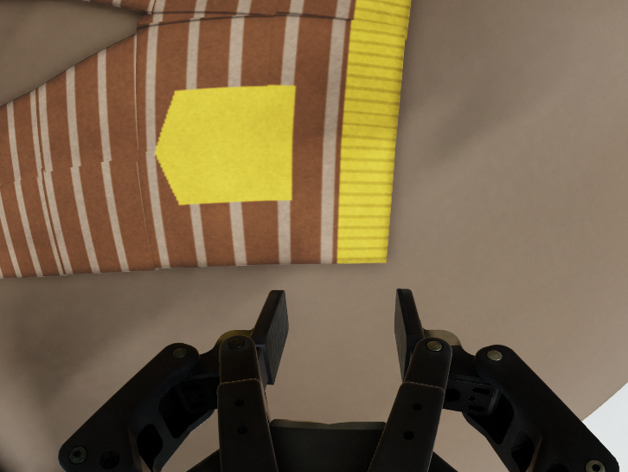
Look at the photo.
[request] Compute the depth of point (236, 247) in camera coordinates.
A) 21cm
B) 14cm
[reply] A
[request] Let me know the depth of point (299, 121).
A) 10cm
B) 5cm
C) 19cm
D) 36cm
[reply] C
[request] Taking point (374, 158) as the reference, how far behind it is point (27, 410) in depth?
A) 3cm
B) 7cm
C) 2cm
[reply] B
